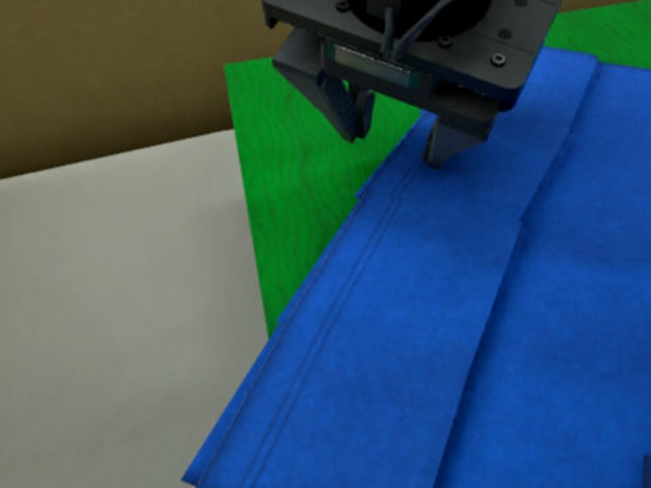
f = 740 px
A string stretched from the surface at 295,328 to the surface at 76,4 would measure thirty-five centimetres.
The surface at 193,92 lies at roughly fifty-nine centimetres from the camera.
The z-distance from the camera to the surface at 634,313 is twenty-nine centimetres.
